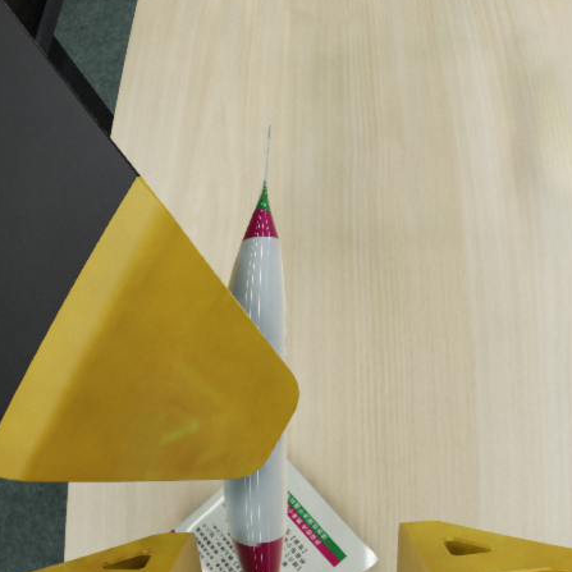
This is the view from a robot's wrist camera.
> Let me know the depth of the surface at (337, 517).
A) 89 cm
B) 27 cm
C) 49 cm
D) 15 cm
B)
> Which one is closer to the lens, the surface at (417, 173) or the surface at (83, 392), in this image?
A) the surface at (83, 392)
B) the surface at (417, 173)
A)
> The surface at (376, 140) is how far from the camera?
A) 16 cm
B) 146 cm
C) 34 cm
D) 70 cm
C)
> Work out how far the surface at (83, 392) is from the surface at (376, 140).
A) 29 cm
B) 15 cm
A)
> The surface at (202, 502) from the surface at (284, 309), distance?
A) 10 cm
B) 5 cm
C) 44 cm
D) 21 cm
D)
